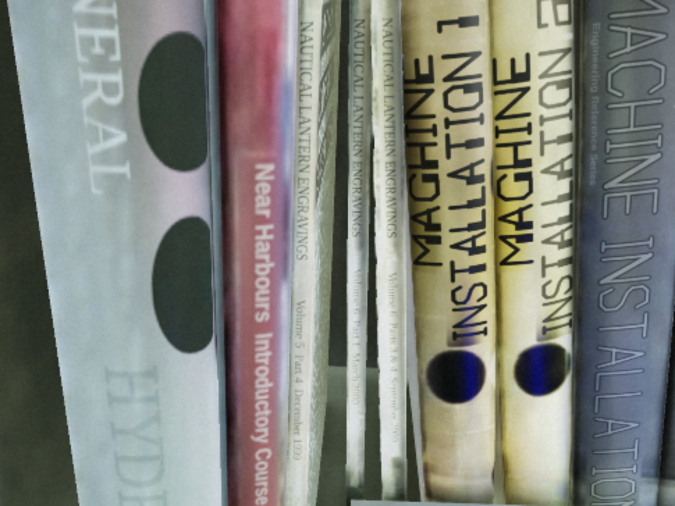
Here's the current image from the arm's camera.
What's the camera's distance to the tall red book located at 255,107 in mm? 166
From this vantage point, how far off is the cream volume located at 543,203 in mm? 236
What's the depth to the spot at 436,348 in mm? 256
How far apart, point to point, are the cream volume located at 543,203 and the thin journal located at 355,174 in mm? 65
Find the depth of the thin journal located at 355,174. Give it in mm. 233
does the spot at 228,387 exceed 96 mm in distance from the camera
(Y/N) Y.
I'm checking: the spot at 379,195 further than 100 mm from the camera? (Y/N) Y.
